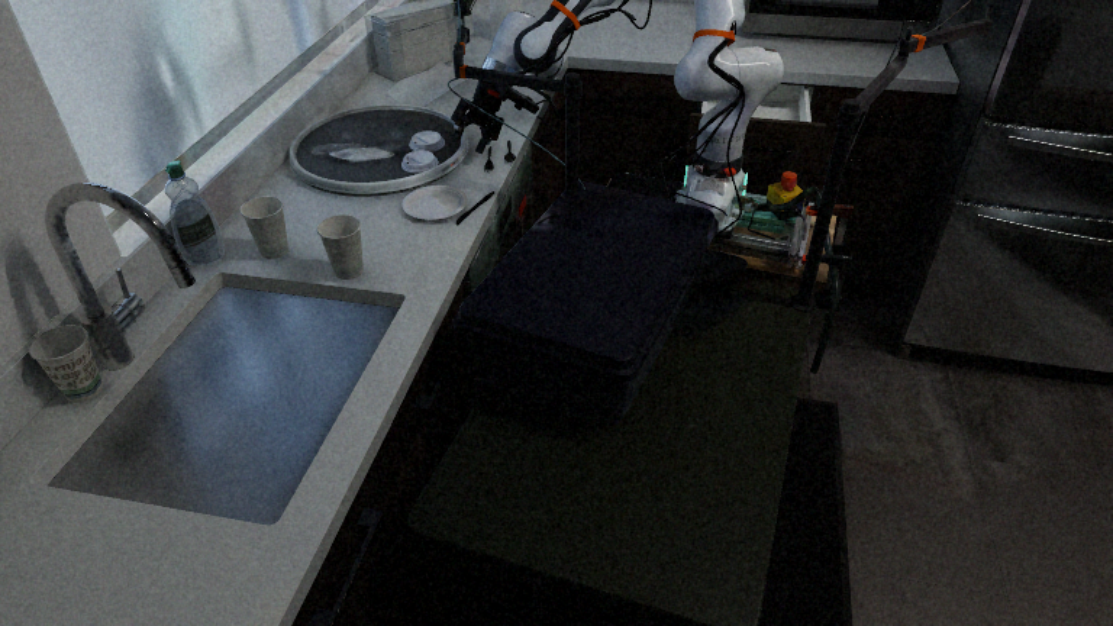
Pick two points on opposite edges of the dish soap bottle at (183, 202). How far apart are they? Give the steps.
True size ≈ 22.5 cm
Opposite edges: (167, 165), (210, 263)
Size in the image = sqrt((210 - 167)^2 + (263 - 165)^2) = 107 px
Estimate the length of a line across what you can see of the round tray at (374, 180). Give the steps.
True size ≈ 44.6 cm
Opposite edges: (289, 160), (467, 140)
Size in the image = sqrt((467 - 289)^2 + (160 - 140)^2) = 179 px
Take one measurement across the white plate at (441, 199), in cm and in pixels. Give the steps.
True size ≈ 15.1 cm
Opposite edges: (401, 202), (466, 202)
Size in the image = 466 - 401 = 65 px
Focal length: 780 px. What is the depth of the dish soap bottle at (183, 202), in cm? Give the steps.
Distance = focal length * true size / size in the image = 780 * 22.5 / 107 = 164.0 cm
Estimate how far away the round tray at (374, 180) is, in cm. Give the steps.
Distance = focal length * true size / size in the image = 780 * 44.6 / 179 = 194.3 cm
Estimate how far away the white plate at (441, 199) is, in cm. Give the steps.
Distance = focal length * true size / size in the image = 780 * 15.1 / 65 = 181.2 cm
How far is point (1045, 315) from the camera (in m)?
2.414
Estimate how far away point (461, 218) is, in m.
1.798
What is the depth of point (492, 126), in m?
1.980
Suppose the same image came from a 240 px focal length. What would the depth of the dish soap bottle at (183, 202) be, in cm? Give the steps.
Distance = focal length * true size / size in the image = 240 * 22.5 / 107 = 50.5 cm
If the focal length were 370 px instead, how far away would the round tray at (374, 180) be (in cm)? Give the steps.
Distance = focal length * true size / size in the image = 370 * 44.6 / 179 = 92.2 cm
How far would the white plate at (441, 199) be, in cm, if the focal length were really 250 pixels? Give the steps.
Distance = focal length * true size / size in the image = 250 * 15.1 / 65 = 58.1 cm
